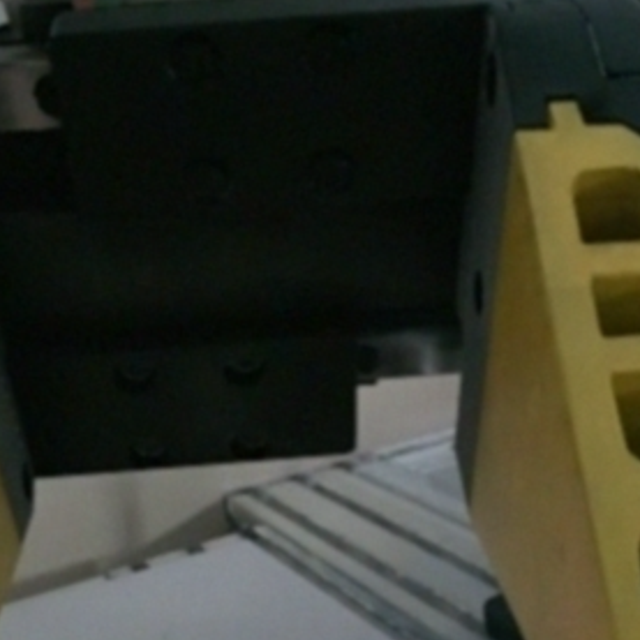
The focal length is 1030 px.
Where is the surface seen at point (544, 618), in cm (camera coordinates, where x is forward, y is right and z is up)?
(10.3, 2.3, -3.0)

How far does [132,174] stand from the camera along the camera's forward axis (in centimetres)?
13.3

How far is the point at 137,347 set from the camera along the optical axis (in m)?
0.15

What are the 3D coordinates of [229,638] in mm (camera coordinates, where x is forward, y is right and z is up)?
(395, -36, -127)

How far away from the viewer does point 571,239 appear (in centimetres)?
10.4

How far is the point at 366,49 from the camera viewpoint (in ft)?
0.42

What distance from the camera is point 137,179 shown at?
13.3 cm

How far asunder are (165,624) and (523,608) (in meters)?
0.33

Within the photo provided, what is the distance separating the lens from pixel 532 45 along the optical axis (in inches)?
4.66

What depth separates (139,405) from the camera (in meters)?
0.15

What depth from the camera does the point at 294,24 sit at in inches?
4.90

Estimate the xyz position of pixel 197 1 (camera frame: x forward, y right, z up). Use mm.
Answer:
(131, -15, 38)

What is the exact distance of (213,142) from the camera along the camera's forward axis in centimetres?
13.1
